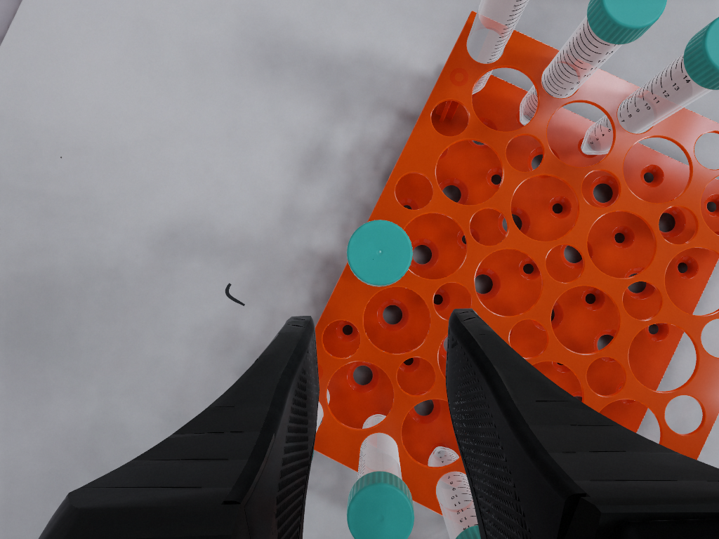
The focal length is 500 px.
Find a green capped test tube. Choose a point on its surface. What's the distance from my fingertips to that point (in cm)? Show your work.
Where the fingertips would meet: at (381, 341), depth ~ 12.4 cm
Green capped test tube: at (651, 107), depth ~ 19.5 cm
Ahead = object depth - fingertip depth = 19.5 - 12.4 = 7.1 cm
Right of the fingertips ~ 10.9 cm
Down from the fingertips ~ -8.1 cm
Distance = sqrt(ahead**2 + right**2 + down**2) = sqrt(7.1**2 + 10.9**2 + (-8.1)**2) = 15.3 cm
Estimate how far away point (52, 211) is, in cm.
28.3
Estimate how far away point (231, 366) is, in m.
0.28
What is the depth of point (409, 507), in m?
0.15
